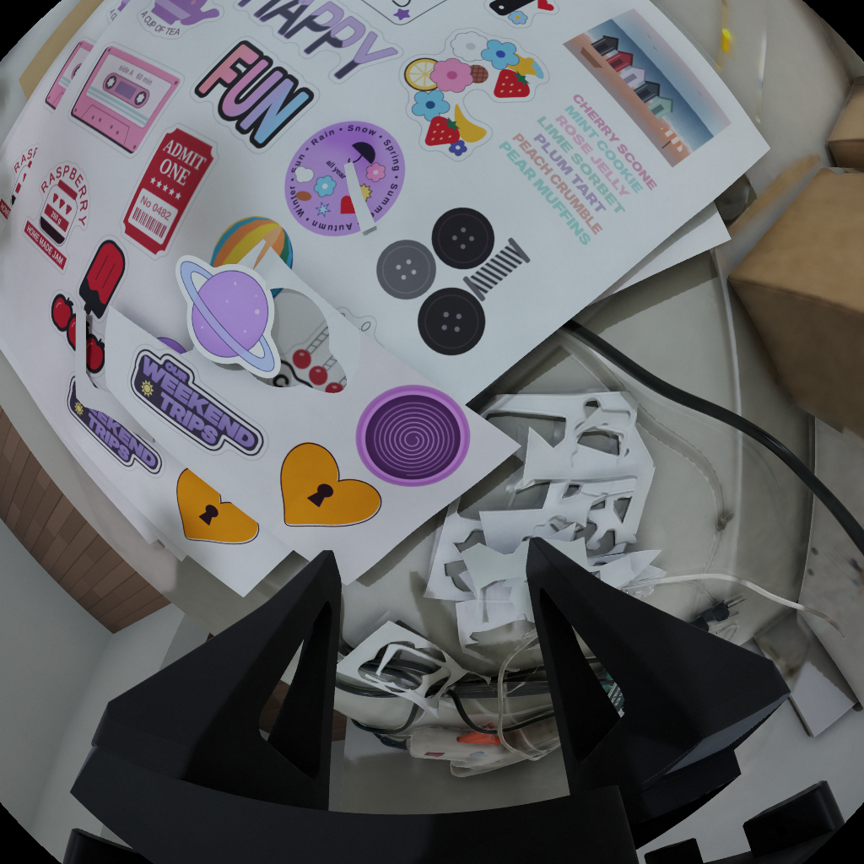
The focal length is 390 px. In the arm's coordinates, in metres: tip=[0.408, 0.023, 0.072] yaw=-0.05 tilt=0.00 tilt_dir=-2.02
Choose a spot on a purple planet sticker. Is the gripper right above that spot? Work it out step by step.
Purple planet sticker: at (231, 315)
Spot straight below the gripper: (428, 490)
Gap right in the picture ≈ -0.061 m
Gap up in the picture ≈ 0.069 m
Picture right, in the arm's axes = (cos(yaw), sin(yaw)) = (cos(-0.05), sin(-0.05)) = (0.999, -0.050)
Picture up, in the arm's axes = (-sin(yaw), cos(yaw)) = (0.050, 0.999)
Move = gap right * picture right + gap up * picture up = -0.061 * (0.999, -0.050) + 0.069 * (0.050, 0.999) = (-0.057, 0.072) m
Goal = tip + move = (0.408, 0.023) + (-0.057, 0.072) = (0.351, 0.095) m
Length of the move = sqrt((-0.057)^2 + 0.072^2) = 0.092 m
Lined up (within 0.02 m)? 0.092 >= 0.02, so no
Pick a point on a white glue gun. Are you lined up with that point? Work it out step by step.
White glue gun: at (450, 743)
Spot straight below the gripper: (428, 490)
Gap right in the picture ≈ 0.003 m
Gap up in the picture ≈ -0.257 m
Picture right, in the arm's axes = (cos(yaw), sin(yaw)) = (cos(-0.05), sin(-0.05)) = (0.999, -0.050)
Picture up, in the arm's axes = (-sin(yaw), cos(yaw)) = (0.050, 0.999)
Move = gap right * picture right + gap up * picture up = 0.003 * (0.999, -0.050) + (-0.257) * (0.050, 0.999) = (-0.010, -0.257) m
Goal = tip + move = (0.408, 0.023) + (-0.010, -0.257) = (0.398, -0.234) m
Length of the move = sqrt((-0.010)^2 + (-0.257)^2) = 0.257 m
Lined up (within 0.02 m)? 0.257 >= 0.02, so no
